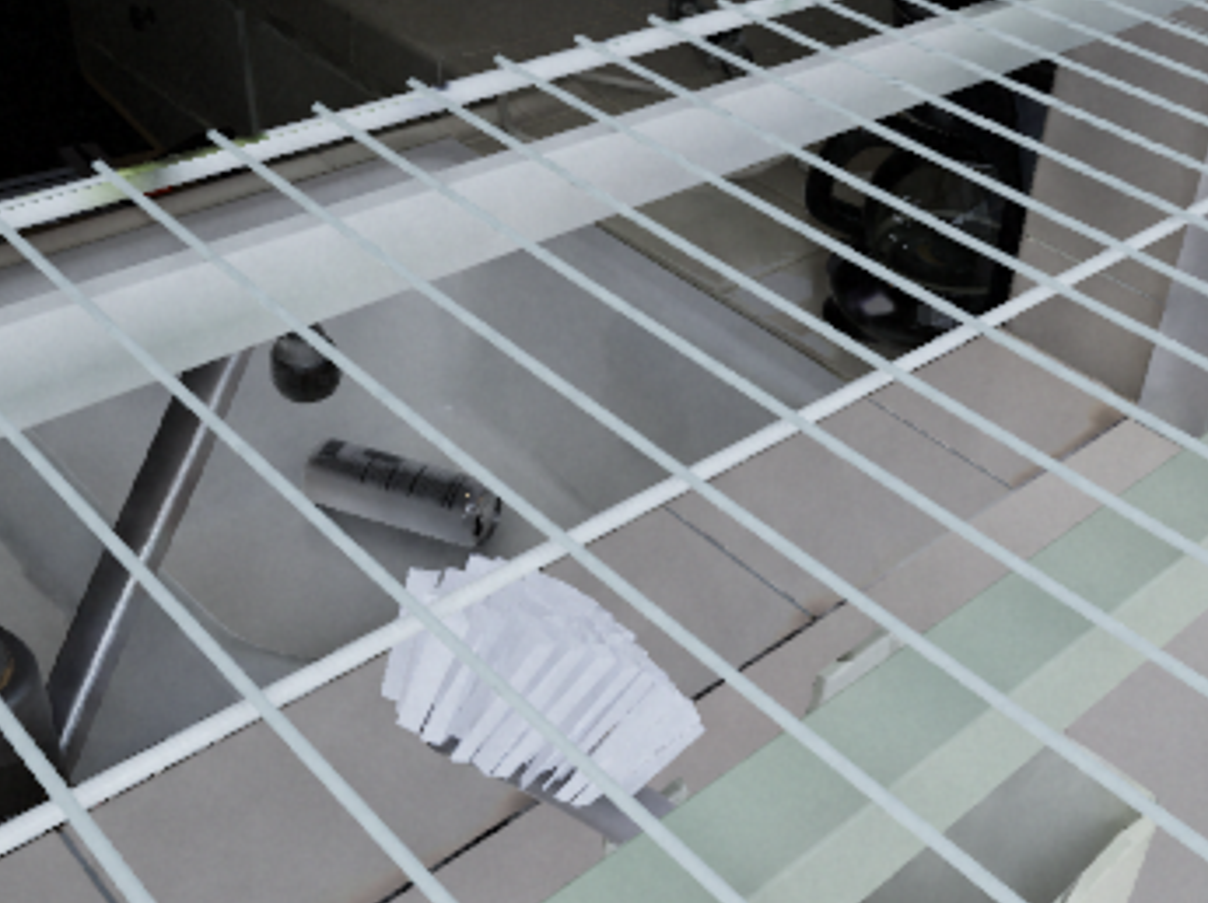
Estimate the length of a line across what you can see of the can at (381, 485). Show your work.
Physical size ≈ 16.3 cm
Edges: (301, 462), (496, 518)
Size in pixels = √((496 - 301)² + (518 - 462)²) = 203 px
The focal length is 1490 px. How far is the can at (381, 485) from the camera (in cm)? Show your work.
Distance from the camera = focal length × physical size / size in pixels = 1490 × 16.3 / 203 = 119.6 cm
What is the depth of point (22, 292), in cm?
103.0
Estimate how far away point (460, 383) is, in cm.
133.7
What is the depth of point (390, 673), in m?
0.334
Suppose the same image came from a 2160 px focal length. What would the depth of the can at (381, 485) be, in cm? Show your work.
Distance from the camera = focal length × physical size / size in pixels = 2160 × 16.3 / 203 = 173.4 cm
